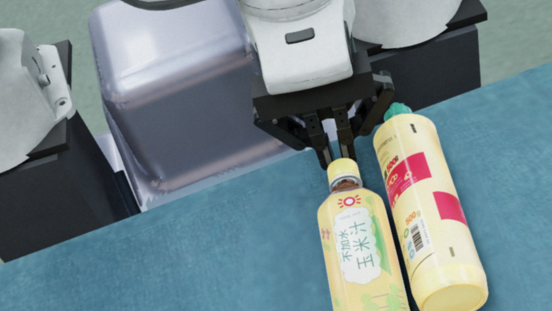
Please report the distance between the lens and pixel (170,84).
Close to 0.891 m.
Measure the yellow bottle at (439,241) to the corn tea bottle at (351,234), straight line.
It's about 0.072 m.
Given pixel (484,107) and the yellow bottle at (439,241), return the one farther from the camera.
Pixel (484,107) is deeper.
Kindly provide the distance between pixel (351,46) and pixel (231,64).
About 0.310 m apart.
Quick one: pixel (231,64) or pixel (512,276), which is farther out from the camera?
Pixel (231,64) is deeper.
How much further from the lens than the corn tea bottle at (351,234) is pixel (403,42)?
Roughly 0.217 m.
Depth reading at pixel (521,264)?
I'd estimate 0.632 m.
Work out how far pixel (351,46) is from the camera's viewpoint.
I'd estimate 0.608 m.
